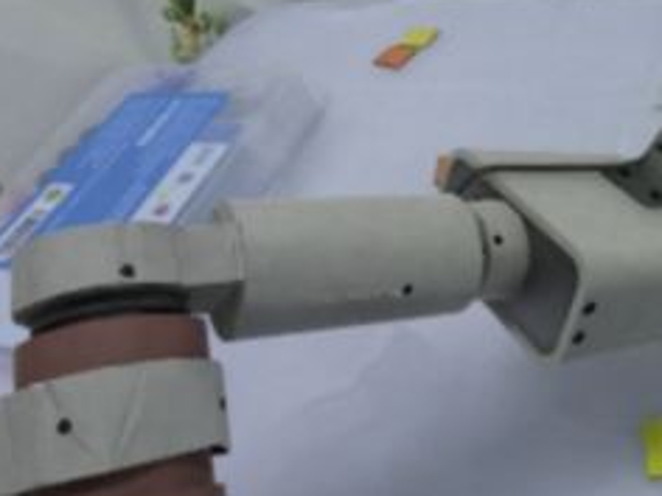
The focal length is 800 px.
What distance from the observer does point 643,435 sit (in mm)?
330

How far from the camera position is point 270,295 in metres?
0.221

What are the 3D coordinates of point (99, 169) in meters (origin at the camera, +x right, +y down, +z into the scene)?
(-0.143, -0.052, 0.525)

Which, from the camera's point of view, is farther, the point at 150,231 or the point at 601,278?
the point at 601,278

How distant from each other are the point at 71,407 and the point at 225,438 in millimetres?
37

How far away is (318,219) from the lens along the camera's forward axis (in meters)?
0.230

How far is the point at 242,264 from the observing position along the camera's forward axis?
0.218 metres

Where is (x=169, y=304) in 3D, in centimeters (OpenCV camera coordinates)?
(-3.9, 1.3, 21.0)

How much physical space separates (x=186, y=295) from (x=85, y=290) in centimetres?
3.7

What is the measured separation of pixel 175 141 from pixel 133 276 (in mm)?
334

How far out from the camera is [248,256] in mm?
218

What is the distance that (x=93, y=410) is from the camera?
0.619 feet

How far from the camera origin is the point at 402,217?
0.791ft

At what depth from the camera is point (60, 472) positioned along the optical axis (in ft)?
0.612

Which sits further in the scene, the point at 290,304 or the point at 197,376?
the point at 290,304

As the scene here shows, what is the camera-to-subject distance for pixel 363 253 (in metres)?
0.231

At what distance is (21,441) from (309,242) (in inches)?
3.22

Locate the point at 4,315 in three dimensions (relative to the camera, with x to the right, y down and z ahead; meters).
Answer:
(-0.165, 0.031, 0.445)

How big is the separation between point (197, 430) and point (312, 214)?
6.6cm
